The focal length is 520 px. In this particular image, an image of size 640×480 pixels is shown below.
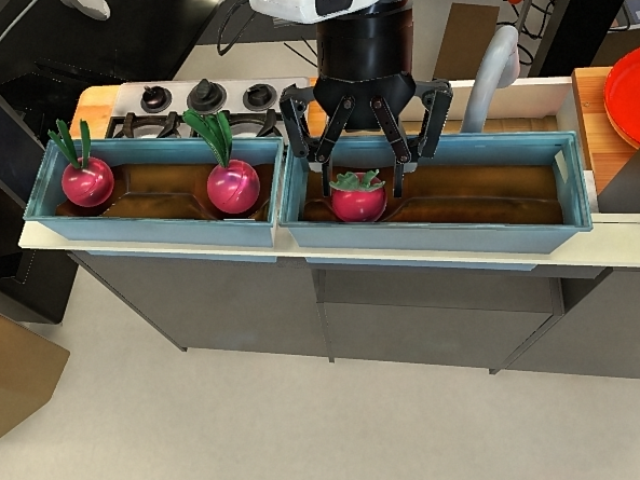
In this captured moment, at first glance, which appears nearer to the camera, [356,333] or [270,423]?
[356,333]

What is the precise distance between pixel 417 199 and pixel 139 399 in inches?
35.23

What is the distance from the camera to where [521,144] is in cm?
51.3

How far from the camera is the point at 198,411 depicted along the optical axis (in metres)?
1.119

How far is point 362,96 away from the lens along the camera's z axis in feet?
1.464

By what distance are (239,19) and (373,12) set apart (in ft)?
4.560

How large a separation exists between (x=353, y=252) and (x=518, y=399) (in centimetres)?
74.2

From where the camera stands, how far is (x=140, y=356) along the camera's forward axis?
46.43 inches

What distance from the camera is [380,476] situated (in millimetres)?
1051

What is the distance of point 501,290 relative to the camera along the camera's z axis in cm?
79.0

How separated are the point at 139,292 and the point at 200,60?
990mm

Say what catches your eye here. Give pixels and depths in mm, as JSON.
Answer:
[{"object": "toy radish", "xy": [223, 188], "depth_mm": 507}, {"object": "grey faucet", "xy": [500, 56], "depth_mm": 488}]

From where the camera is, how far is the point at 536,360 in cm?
99.8

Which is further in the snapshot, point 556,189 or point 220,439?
point 220,439

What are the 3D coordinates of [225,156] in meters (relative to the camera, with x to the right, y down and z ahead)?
(-0.094, -0.081, 0.506)

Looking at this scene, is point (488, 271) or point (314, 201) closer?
point (314, 201)

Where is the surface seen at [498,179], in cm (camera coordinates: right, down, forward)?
(16.4, -5.6, 51.9)

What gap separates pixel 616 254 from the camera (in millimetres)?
524
